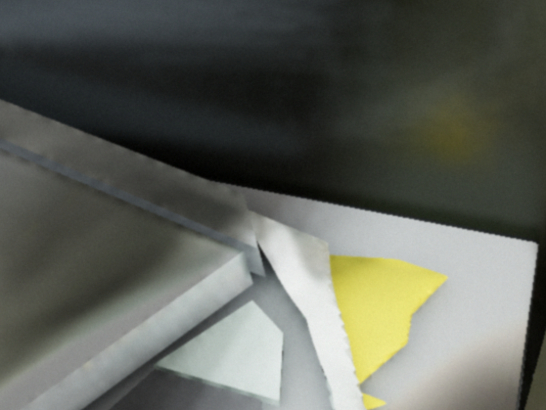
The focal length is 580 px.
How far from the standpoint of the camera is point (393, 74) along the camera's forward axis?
144 mm

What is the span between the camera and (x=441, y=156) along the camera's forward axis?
151 millimetres

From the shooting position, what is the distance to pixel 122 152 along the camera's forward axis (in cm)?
17.4

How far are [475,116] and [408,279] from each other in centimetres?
4.4

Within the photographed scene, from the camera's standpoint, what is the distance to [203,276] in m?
0.133

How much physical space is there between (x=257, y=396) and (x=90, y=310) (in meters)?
0.040

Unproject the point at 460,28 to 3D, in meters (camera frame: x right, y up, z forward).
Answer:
(0.043, 0.040, 0.131)

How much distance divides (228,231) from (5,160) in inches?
2.72

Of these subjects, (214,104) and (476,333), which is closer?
(476,333)

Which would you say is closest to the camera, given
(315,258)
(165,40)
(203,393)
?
(203,393)

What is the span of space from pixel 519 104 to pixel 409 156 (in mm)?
32

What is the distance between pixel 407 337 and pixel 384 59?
67mm

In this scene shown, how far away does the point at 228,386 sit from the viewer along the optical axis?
0.118m

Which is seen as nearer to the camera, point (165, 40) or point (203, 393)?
point (203, 393)

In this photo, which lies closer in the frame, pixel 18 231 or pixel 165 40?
pixel 18 231

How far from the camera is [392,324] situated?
0.125 m

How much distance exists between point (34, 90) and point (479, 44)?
0.484ft

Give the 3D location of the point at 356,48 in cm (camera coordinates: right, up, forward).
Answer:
(2.1, 3.9, 14.5)

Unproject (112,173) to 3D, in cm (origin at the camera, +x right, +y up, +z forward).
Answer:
(-4.4, 0.9, 16.3)

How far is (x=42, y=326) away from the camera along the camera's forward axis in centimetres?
12.3

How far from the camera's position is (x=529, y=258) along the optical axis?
14.4 cm

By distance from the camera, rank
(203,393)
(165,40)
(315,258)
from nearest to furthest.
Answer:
(203,393), (315,258), (165,40)

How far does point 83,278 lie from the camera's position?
0.133m
